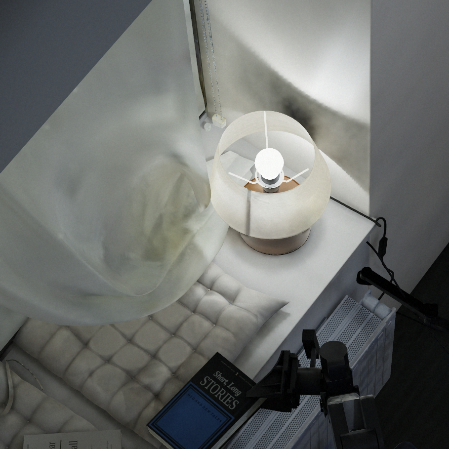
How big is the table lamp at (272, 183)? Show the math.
Actual span ≈ 27.2 cm
Edge pixels: (222, 134), (314, 223)
Apparent span = sqrt((314 - 222)^2 + (223 - 134)^2) = 128 px
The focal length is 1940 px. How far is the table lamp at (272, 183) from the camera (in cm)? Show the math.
Depth = focal length * actual span / apparent span = 1940 * 27.2 / 128 = 412.2 cm
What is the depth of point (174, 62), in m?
3.486
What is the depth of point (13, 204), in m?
3.155
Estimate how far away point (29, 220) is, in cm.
324.0
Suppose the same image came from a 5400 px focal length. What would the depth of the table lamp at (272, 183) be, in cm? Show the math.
Depth = focal length * actual span / apparent span = 5400 * 27.2 / 128 = 1147.5 cm
